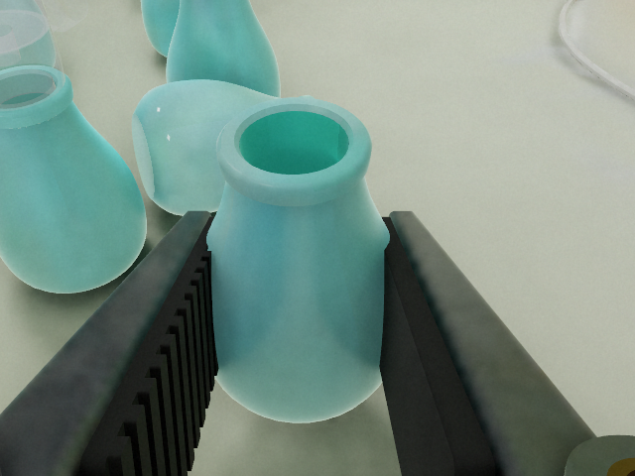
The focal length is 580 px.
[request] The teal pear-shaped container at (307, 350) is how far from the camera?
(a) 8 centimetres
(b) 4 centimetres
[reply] (a)
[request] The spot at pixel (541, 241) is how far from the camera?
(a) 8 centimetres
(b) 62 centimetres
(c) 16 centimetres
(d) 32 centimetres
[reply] (c)
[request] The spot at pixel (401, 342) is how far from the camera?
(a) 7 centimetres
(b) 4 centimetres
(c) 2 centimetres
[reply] (a)
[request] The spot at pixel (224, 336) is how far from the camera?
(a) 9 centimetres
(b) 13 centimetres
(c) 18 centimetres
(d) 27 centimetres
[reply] (a)
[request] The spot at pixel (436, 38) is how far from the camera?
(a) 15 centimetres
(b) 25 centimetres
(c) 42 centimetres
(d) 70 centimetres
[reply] (b)
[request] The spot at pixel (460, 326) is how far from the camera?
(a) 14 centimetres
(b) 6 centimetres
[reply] (b)
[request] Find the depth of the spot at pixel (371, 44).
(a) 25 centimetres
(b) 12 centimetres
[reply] (a)
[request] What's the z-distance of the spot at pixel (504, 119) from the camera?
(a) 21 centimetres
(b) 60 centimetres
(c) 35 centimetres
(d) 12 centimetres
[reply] (a)
